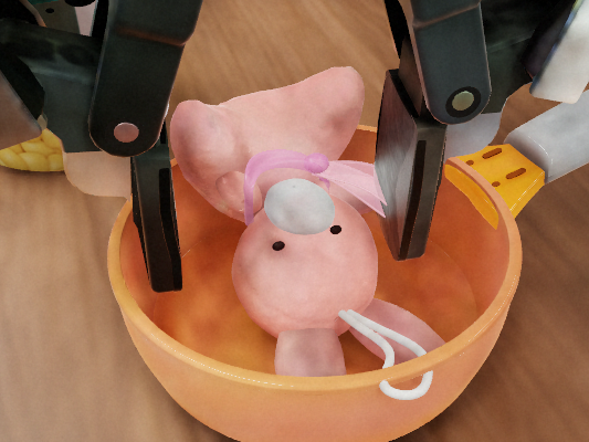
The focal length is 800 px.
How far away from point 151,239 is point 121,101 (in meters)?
0.03

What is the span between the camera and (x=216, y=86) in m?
0.27

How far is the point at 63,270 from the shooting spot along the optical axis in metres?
0.21

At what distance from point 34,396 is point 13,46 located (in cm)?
8.4

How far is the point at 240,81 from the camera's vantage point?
27.5cm

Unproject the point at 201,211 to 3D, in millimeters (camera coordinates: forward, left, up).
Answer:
(209, 24, 2)

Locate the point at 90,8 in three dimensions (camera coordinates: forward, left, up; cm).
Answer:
(20.9, 5.3, 5.5)

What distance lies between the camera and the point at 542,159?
7.41 inches

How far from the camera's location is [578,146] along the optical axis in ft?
0.62

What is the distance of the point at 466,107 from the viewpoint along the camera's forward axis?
0.15m

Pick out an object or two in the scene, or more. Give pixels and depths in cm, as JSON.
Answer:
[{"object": "pink plush", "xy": [244, 153], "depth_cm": 17.5}]

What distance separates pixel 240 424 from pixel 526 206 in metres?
0.12

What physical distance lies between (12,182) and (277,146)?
0.309 feet

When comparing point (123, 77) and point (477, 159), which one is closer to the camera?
point (123, 77)

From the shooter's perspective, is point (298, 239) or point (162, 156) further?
point (298, 239)

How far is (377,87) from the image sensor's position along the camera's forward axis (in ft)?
0.89

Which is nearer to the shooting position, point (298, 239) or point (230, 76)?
point (298, 239)

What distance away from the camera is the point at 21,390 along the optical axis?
0.18 metres
